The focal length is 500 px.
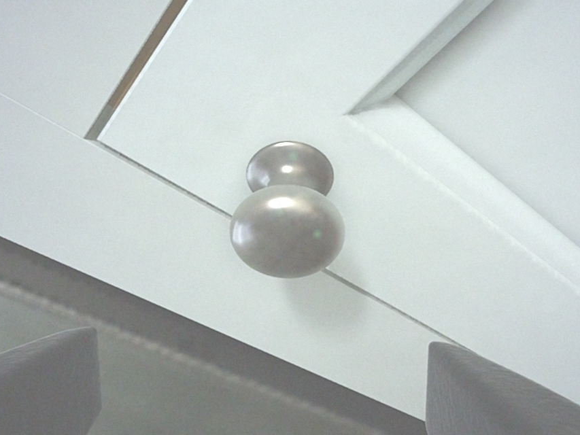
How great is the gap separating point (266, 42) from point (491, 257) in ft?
0.346

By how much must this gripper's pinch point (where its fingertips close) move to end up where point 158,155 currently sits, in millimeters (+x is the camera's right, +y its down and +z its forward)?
(-34, -45, 58)

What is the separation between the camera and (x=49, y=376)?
0.239 ft

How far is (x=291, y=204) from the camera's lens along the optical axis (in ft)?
0.394

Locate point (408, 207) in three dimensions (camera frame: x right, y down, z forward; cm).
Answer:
(3.7, -0.3, 15.6)

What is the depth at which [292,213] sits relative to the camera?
12.0 centimetres

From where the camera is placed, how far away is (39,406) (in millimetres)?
71

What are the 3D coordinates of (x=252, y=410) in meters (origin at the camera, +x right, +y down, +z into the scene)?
(-0.018, 0.093, 0.244)

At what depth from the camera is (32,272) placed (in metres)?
0.194

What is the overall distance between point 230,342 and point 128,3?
16.0cm

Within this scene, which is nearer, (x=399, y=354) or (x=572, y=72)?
(x=572, y=72)

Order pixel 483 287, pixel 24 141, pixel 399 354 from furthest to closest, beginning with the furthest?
pixel 399 354 → pixel 483 287 → pixel 24 141

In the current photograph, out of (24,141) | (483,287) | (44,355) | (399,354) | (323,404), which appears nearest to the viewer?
(44,355)

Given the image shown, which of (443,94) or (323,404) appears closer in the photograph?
(443,94)

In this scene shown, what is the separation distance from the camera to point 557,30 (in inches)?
4.94

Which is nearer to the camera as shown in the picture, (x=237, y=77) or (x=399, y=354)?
(x=237, y=77)

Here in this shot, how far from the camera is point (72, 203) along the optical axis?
6.25 inches

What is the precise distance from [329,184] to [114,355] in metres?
0.125

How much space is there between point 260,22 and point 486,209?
9.2 cm

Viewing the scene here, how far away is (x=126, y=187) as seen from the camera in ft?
0.504

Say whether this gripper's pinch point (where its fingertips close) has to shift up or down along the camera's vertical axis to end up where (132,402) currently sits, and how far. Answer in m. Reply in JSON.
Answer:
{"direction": "down", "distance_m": 0.060}

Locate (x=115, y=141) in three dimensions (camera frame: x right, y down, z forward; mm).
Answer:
(-49, -21, 143)

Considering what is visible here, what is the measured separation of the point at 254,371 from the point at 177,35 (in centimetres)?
16.2

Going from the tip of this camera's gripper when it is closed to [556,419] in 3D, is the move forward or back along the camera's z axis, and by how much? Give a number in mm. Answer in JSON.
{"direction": "back", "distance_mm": 33}

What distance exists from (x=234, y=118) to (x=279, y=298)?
3.10 inches

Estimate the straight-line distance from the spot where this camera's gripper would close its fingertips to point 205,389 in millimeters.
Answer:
156

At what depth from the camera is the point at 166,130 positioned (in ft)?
0.457
